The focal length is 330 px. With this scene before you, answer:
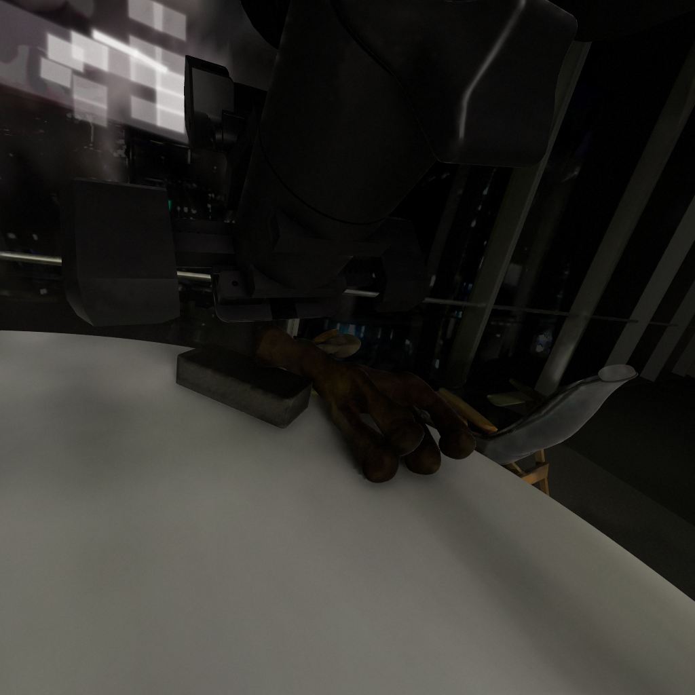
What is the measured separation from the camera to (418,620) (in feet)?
0.554

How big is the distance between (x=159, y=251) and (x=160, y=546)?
0.152m

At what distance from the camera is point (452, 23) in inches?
2.42

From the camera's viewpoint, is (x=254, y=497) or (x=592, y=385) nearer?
(x=254, y=497)

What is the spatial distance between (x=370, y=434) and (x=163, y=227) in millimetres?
203

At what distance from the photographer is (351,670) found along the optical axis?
14.4cm

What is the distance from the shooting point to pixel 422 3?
6.3 centimetres

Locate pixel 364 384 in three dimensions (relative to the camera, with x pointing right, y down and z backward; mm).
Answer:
(15, 33, -289)

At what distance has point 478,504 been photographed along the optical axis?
0.257 metres

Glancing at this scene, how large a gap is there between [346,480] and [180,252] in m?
0.192

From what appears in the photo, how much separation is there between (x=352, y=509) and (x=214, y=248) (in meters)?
0.186

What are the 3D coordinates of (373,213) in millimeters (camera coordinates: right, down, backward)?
(9, -46, -114)

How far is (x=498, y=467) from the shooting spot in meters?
0.310

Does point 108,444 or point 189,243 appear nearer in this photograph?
point 189,243

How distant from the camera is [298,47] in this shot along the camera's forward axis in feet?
0.259

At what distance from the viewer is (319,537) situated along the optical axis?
0.200 m

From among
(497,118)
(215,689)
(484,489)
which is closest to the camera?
(497,118)
